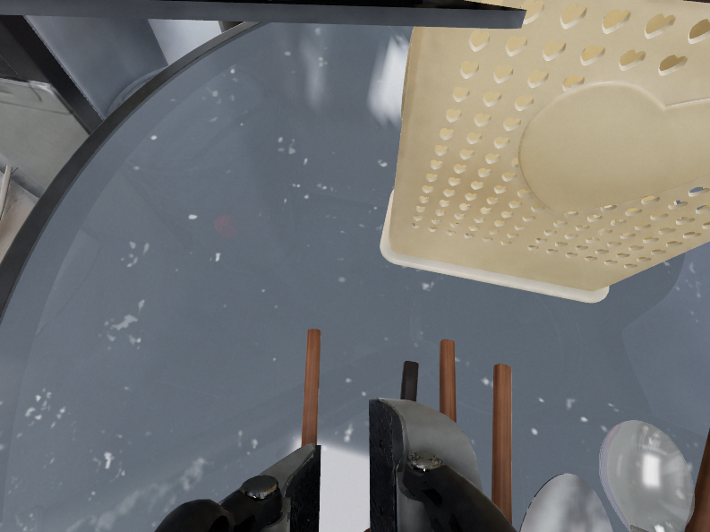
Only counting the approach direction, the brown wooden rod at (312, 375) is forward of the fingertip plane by 3.6 centimeters.
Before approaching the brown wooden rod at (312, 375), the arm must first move 1.7 centimeters left and 2.4 centimeters up.
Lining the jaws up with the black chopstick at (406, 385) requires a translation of 2.9 centimeters right and 1.9 centimeters up.
